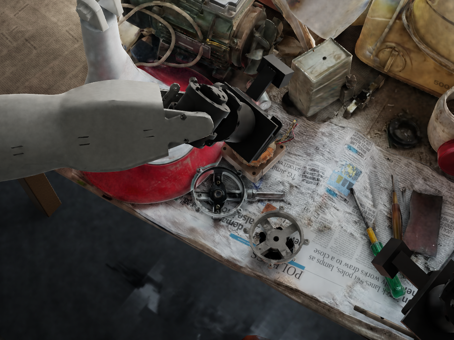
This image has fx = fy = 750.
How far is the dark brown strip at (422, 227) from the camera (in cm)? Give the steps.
True span ≈ 9.7 cm
Edges: (418, 254), (429, 194)
Span in the image = √((429 − 418)² + (254 − 194)²) = 61 px
Depth = focal length × true span ÷ span in the image = 750 × 9.7 ÷ 61 = 119.3 cm
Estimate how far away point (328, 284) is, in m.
1.105
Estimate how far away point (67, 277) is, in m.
1.880
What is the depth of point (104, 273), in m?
1.883
